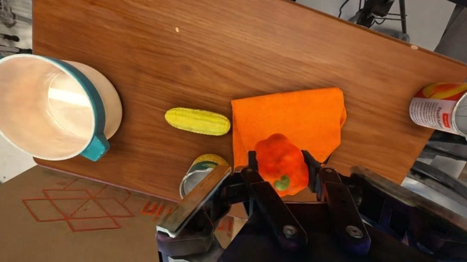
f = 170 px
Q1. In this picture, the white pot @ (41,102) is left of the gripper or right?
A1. Left, I think.

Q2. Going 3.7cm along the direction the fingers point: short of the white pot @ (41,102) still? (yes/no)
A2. Yes.

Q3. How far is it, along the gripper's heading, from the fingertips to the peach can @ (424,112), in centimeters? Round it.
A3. 8cm more.

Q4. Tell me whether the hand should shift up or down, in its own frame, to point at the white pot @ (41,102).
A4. Move the gripper up.

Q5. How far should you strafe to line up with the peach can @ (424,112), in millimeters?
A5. 212mm right, roughly.

